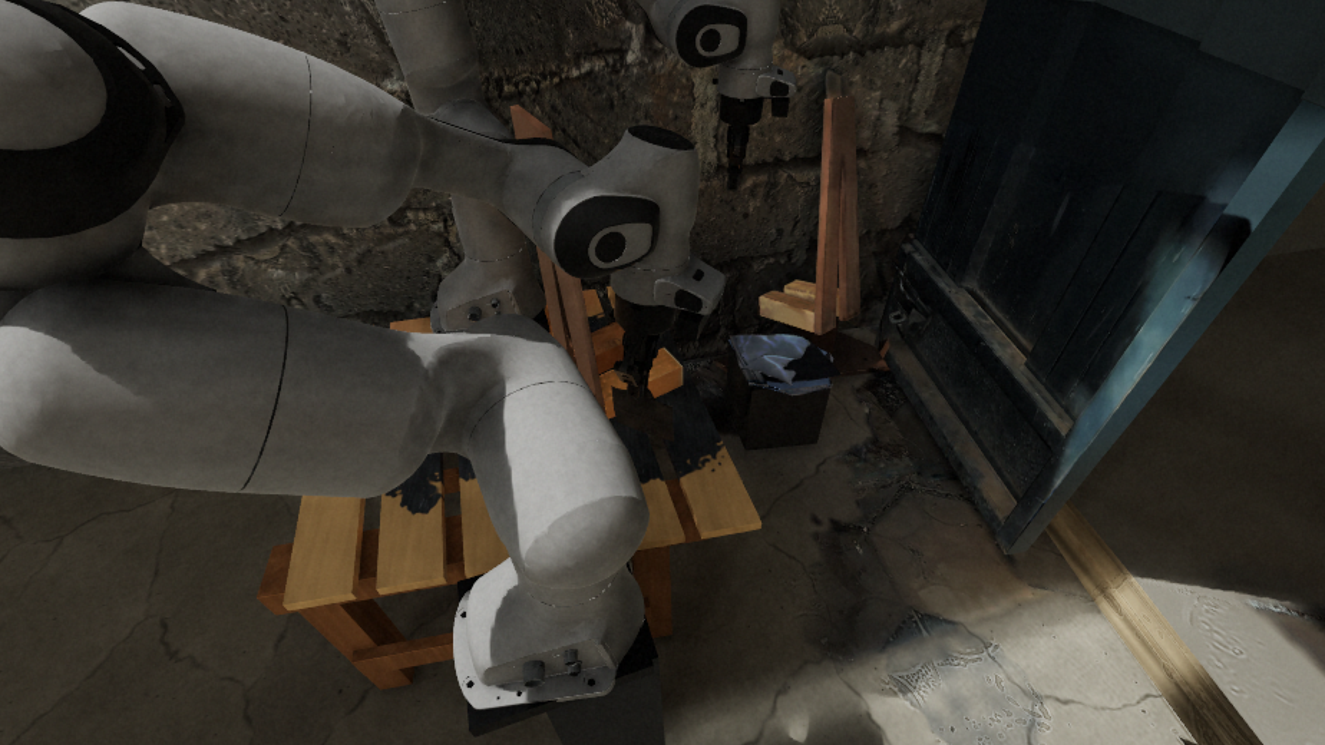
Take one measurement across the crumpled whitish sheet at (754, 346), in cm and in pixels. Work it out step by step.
Actual size: about 15.9 cm
Edge pixels: (729, 338), (792, 360)
Size in pixels = sqrt((792 - 729)^2 + (360 - 338)^2) = 67 px
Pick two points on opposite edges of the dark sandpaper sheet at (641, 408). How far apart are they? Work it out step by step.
Actual size: about 9.0 cm
Edge pixels: (612, 399), (672, 419)
Size in pixels = sqrt((672 - 612)^2 + (419 - 399)^2) = 63 px
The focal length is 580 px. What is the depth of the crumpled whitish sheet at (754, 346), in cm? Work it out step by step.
Depth = focal length * actual size / size in pixels = 580 * 15.9 / 67 = 137.6 cm
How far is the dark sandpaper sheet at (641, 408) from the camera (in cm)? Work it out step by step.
Depth = focal length * actual size / size in pixels = 580 * 9.0 / 63 = 82.9 cm
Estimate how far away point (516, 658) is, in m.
0.594
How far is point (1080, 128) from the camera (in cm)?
90.5
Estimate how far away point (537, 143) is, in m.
0.597
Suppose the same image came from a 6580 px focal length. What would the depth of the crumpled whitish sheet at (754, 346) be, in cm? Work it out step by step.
Depth = focal length * actual size / size in pixels = 6580 * 15.9 / 67 = 1561.5 cm
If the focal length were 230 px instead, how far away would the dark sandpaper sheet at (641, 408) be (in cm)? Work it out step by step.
Depth = focal length * actual size / size in pixels = 230 * 9.0 / 63 = 32.9 cm
